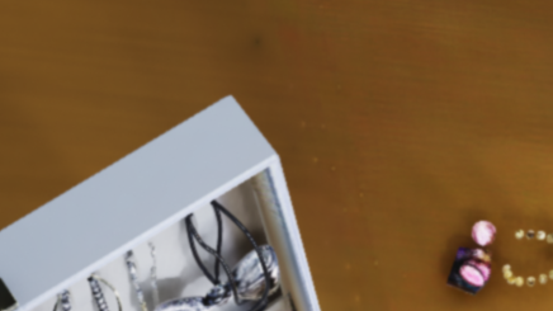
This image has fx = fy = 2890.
Subtracting the depth of the spot at pixel column 135, row 187 from that of the spot at pixel column 505, row 269 gives 8.1 in.
The depth of the silver pendant necklace at column 250, row 283 is 40.3 in.
The camera depth at the spot at pixel column 214, row 229 is 40.1 in.
The camera's distance to the spot at pixel column 174, row 263 comes out to 40.1 in.
From the viewpoint of this photo, the spot at pixel column 189, row 277 is 40.5 in away.
By my estimate, the spot at pixel column 242, row 279 is 40.2 in from the camera.
